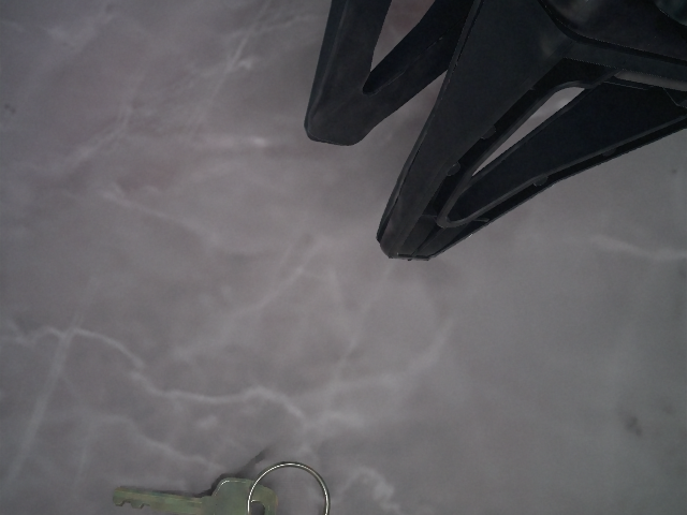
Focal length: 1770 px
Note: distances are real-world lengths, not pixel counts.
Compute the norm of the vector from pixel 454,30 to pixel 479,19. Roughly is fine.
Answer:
approx. 6 cm
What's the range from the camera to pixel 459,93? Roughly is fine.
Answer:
approx. 33 cm
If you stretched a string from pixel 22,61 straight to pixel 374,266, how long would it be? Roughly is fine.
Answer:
approx. 11 cm
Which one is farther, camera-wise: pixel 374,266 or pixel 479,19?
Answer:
pixel 374,266
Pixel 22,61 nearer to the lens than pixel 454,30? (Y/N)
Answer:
N
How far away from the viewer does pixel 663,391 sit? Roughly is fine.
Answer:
approx. 41 cm
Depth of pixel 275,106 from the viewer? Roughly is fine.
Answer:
approx. 44 cm
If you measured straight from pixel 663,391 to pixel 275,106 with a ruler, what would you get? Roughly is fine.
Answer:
approx. 12 cm
